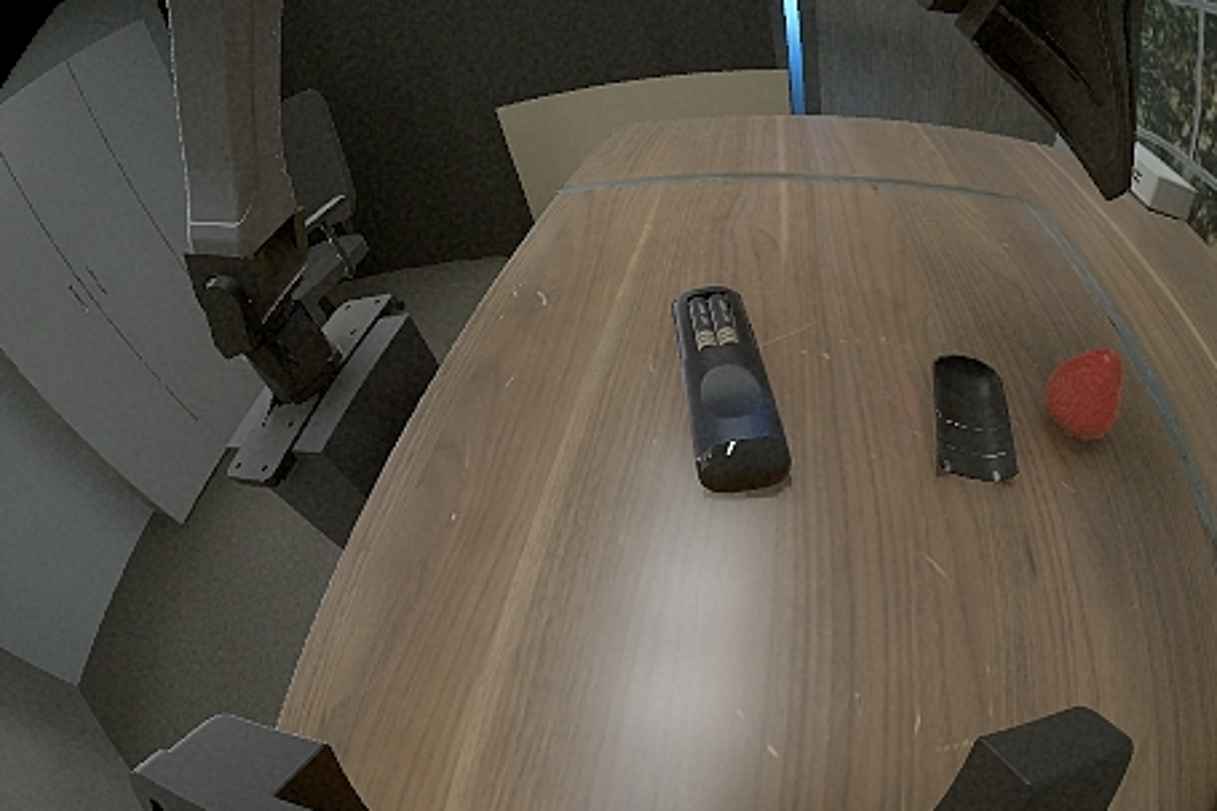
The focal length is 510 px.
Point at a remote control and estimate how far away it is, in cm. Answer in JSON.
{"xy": [718, 386], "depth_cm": 23.2}
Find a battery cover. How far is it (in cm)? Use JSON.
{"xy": [969, 386], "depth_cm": 22.5}
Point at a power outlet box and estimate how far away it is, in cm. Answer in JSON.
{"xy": [1148, 183], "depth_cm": 30.2}
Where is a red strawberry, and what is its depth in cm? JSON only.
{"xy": [1084, 397], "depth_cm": 17.5}
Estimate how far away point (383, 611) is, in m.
0.21
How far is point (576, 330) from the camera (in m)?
0.31
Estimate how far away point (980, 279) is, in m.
0.28
